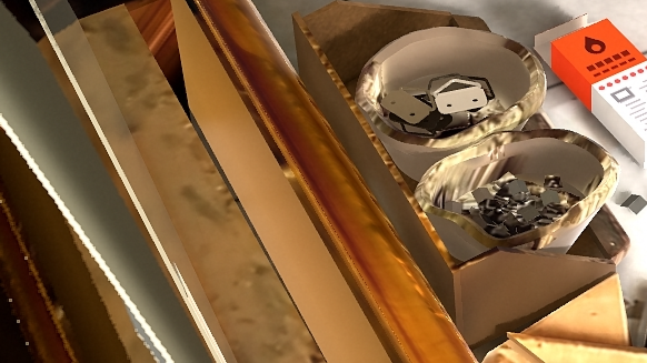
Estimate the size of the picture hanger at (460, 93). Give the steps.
Physical size: about 2.8 cm
Edge pixels: (434, 99), (483, 89)
Size in the image = sqrt((483 - 434)^2 + (99 - 89)^2) = 50 px
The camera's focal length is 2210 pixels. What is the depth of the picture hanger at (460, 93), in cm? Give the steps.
Distance from the camera = focal length * physical size / size in the image = 2210 * 2.8 / 50 = 123.8 cm
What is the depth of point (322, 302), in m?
1.137
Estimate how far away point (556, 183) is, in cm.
119.6
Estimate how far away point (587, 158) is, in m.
1.196
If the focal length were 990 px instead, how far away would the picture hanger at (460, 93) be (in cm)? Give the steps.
Distance from the camera = focal length * physical size / size in the image = 990 * 2.8 / 50 = 55.4 cm
